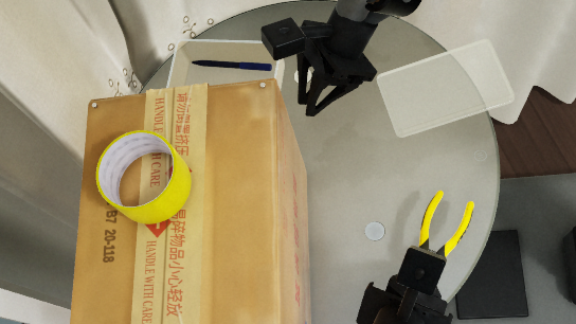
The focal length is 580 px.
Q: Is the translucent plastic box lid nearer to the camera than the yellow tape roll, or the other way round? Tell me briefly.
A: Looks like the yellow tape roll.
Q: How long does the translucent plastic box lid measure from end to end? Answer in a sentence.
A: I'd put the translucent plastic box lid at 0.173m.
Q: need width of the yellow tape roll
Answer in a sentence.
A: I'd put it at 0.095m.
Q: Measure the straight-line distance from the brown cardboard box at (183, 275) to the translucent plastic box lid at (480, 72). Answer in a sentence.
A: It comes to 0.557m.
